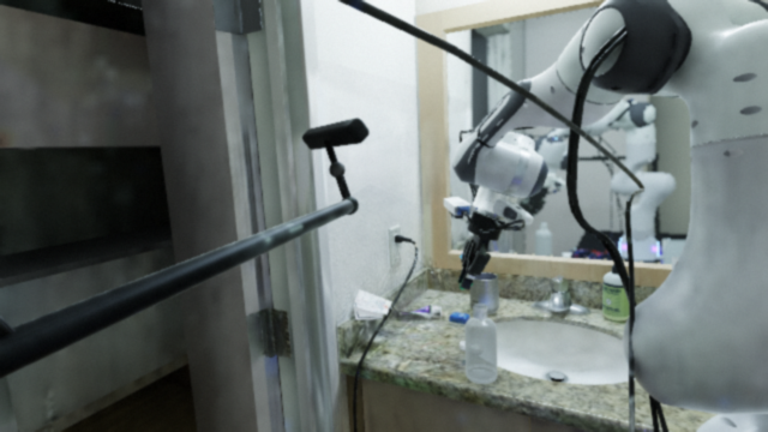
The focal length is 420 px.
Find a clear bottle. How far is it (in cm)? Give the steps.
Pixel: (474, 335)
Edges: (480, 319), (481, 383)
Apparent size = sqrt((481 - 480)**2 + (383 - 319)**2) = 64 px
Actual size ~ 13.5 cm
Depth = focal length * actual size / apparent size = 420 * 13.5 / 64 = 88.6 cm
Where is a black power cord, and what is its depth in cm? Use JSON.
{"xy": [402, 239], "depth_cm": 126.0}
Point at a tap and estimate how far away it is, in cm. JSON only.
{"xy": [565, 305], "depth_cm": 120.3}
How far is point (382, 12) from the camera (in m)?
0.193
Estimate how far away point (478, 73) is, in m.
1.313
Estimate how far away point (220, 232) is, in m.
1.084
